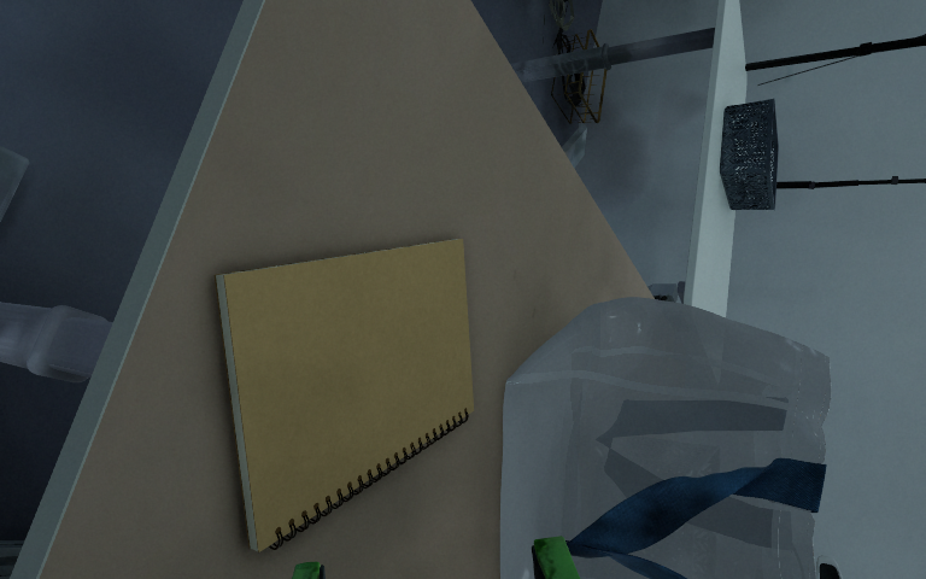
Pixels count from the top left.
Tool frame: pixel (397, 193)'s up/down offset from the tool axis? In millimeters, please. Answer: Up by 103 millimetres
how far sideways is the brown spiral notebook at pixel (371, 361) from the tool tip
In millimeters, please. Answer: Left by 31 millimetres
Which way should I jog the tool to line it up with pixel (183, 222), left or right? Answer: Left
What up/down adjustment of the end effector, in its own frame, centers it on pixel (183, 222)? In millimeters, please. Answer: Up by 89 millimetres
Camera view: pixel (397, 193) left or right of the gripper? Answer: Left
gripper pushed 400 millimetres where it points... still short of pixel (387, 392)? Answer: No
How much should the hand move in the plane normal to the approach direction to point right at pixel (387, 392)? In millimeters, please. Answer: Left by 23 millimetres; down by 22 millimetres
